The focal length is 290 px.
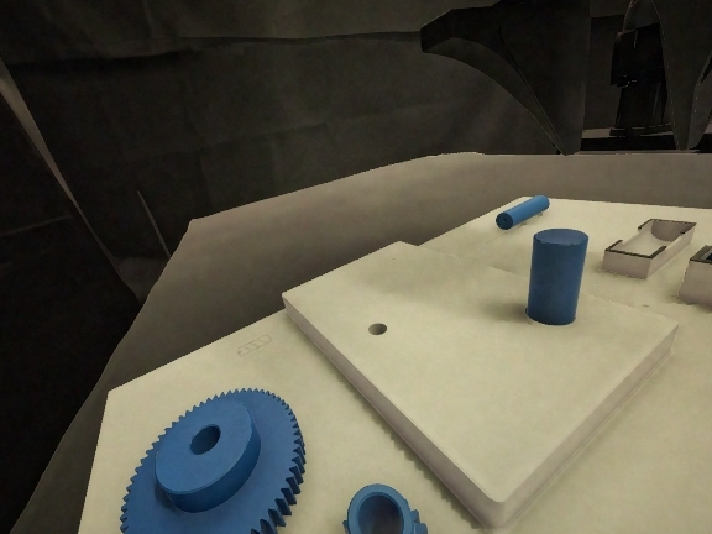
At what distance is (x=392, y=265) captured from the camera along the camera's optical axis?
0.672 ft

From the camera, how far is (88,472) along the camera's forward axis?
4.26 inches

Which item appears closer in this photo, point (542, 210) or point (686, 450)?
point (686, 450)

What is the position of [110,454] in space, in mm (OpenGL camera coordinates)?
(-108, -82, -113)

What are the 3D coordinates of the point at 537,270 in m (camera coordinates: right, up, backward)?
(0.069, -0.001, -0.129)

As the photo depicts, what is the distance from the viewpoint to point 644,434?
0.344 ft

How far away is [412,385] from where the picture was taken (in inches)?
4.47

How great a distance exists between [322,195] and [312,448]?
19.77 inches

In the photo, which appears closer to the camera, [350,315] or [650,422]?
[650,422]

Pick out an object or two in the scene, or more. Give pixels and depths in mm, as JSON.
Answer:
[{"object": "large blue gear", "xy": [240, 491], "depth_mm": 88}, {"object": "thin blue cylinder", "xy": [525, 207], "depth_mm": 262}]

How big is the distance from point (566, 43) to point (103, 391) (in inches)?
12.73

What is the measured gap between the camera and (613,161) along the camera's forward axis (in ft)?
1.344

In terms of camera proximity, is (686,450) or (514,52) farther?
(514,52)

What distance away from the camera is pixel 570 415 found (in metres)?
0.098

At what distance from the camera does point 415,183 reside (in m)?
0.506

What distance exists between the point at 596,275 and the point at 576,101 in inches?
3.93

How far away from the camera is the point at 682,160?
14.38 inches

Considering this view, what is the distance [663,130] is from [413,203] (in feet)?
1.033
